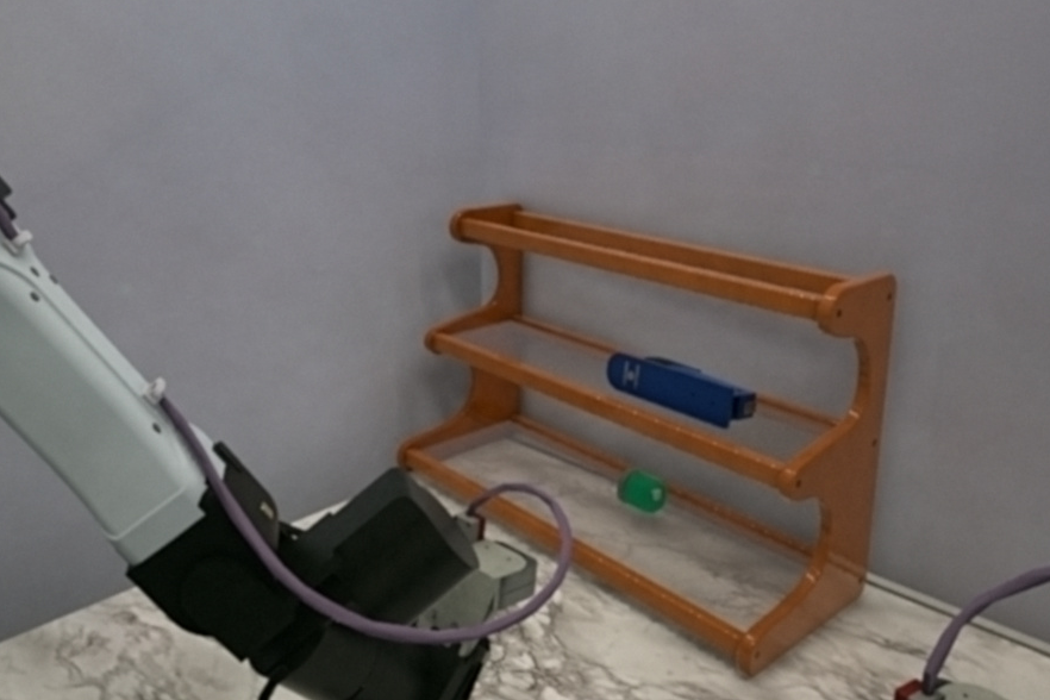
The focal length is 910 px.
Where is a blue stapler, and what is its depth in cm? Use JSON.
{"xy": [656, 387], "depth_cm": 87.4}
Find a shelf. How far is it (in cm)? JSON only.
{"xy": [704, 542], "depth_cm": 88.5}
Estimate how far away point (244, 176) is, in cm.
94.3
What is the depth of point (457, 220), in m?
1.069
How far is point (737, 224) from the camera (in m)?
0.934
